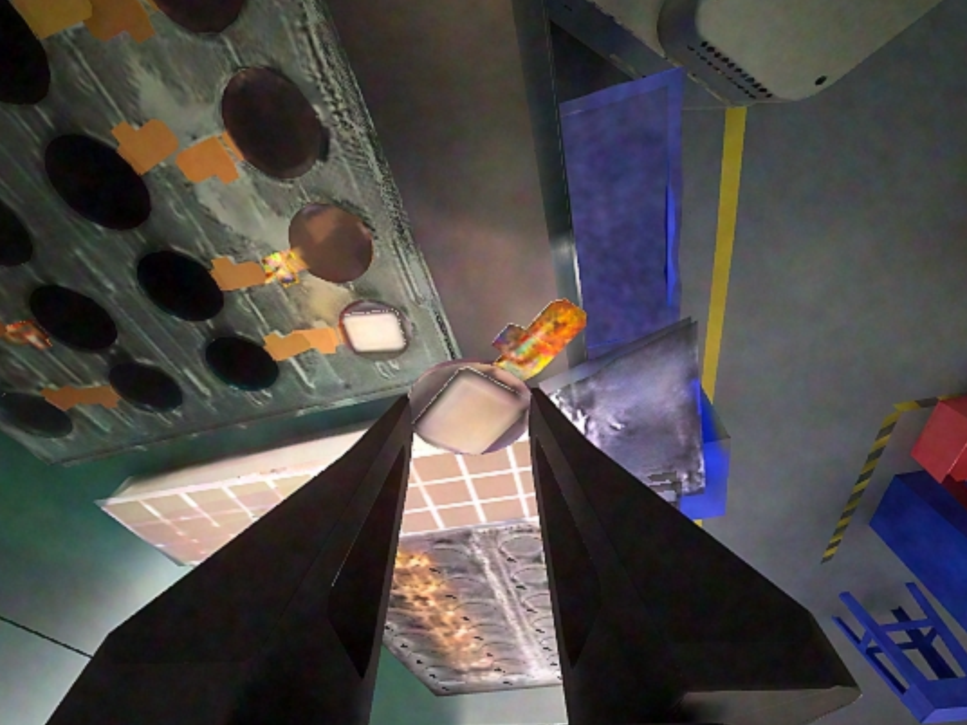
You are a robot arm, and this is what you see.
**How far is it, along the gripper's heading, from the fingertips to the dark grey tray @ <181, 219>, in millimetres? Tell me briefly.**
Still 87 mm.

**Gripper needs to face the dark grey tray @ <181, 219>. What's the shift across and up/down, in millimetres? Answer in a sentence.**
Adjust 140 mm left and 37 mm up.

